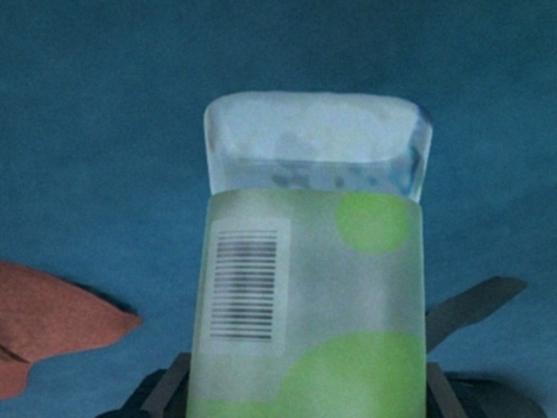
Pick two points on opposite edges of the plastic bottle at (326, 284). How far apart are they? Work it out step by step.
True size ≈ 5.3 cm
Opposite edges: (198, 282), (423, 287)
Size in pixels = √((423 - 198)² + (287 - 282)²) = 225 px
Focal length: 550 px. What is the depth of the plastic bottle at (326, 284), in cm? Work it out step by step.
Distance = focal length × true size / size in pixels = 550 × 5.3 / 225 = 13.0 cm
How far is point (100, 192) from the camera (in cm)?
23.5
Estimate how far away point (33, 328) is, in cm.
28.7
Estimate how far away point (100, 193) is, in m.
0.236
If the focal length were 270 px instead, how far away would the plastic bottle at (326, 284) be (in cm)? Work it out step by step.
Distance = focal length × true size / size in pixels = 270 × 5.3 / 225 = 6.4 cm
